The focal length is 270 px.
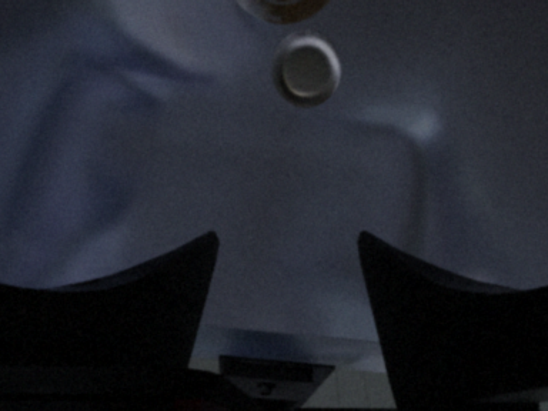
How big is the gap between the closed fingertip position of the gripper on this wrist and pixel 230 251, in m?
0.088

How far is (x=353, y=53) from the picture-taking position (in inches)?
9.27

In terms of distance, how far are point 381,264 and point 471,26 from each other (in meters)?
0.224

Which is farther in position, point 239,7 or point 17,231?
point 239,7

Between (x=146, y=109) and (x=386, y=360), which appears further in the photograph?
(x=146, y=109)

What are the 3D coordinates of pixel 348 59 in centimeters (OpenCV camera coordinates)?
(7.0, -13.4, 23.9)

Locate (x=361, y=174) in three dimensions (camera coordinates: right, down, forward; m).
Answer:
(0.103, -0.035, 0.298)

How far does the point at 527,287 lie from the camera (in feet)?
0.484

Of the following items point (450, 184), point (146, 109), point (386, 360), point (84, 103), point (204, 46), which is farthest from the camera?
point (146, 109)

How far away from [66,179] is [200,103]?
137mm

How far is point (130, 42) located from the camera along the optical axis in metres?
0.251

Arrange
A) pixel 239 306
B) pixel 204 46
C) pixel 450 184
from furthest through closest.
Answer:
pixel 204 46, pixel 450 184, pixel 239 306

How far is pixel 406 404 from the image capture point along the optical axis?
92 millimetres

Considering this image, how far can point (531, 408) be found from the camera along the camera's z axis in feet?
0.199

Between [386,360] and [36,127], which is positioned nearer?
[386,360]

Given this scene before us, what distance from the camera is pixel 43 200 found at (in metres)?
0.218

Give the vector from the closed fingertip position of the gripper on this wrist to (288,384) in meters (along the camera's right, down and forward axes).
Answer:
(0.006, 0.137, 0.076)

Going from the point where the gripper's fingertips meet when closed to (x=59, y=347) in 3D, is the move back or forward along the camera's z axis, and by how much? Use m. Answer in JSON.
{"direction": "back", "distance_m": 0.087}

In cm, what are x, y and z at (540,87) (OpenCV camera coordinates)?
(16.2, -7.1, 14.9)

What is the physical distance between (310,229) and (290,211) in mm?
26

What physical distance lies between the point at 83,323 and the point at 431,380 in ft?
0.303

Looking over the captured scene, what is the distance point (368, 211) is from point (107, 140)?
272mm

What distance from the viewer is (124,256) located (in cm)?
20.7

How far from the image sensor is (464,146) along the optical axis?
20.6 cm

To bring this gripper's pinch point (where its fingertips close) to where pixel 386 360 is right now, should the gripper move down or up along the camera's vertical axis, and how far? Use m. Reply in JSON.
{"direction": "down", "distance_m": 0.053}

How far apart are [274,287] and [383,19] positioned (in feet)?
0.777

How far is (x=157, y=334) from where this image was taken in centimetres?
9.4
